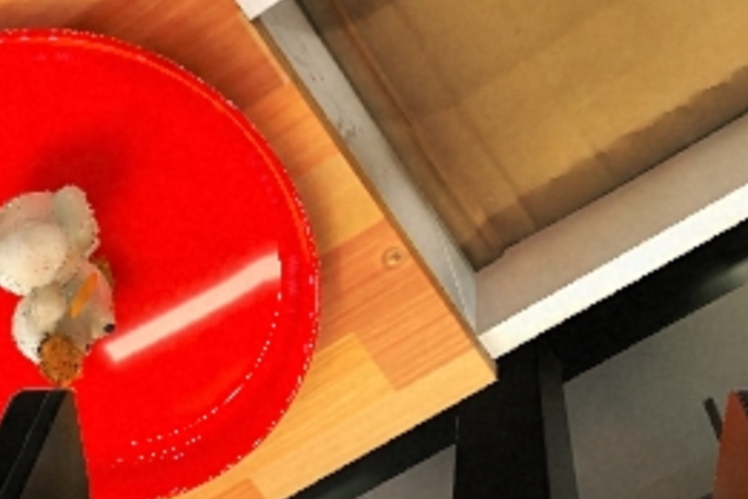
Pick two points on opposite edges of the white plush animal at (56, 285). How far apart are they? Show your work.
Physical size: about 5.8 cm
Edges: (20, 195), (85, 355)
Size in the image = sqrt((85 - 20)^2 + (355 - 195)^2) = 173 px
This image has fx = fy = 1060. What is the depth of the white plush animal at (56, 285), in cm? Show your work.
Depth = focal length * physical size / size in the image = 1060 * 5.8 / 173 = 35.5 cm
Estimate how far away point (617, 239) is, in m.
0.41
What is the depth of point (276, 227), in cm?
38.5
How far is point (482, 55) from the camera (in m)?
0.46
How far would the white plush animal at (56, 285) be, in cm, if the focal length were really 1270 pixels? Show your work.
Depth = focal length * physical size / size in the image = 1270 * 5.8 / 173 = 42.6 cm
